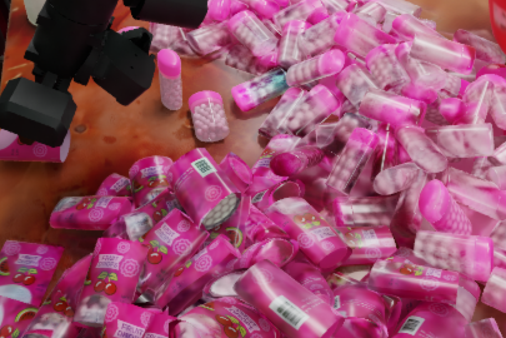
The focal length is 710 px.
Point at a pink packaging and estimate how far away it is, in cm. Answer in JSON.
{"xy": [99, 217], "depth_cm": 62.1}
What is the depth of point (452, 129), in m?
0.668
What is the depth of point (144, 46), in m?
0.678
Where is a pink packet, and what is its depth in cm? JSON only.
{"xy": [15, 269], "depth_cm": 61.5}
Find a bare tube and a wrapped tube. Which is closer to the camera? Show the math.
Bare tube: at (304, 114), depth ≈ 74.1 cm
Wrapped tube: at (198, 189), depth ≈ 57.9 cm
Depths: 57.9 < 74.1
Closer: wrapped tube
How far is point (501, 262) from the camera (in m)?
0.605
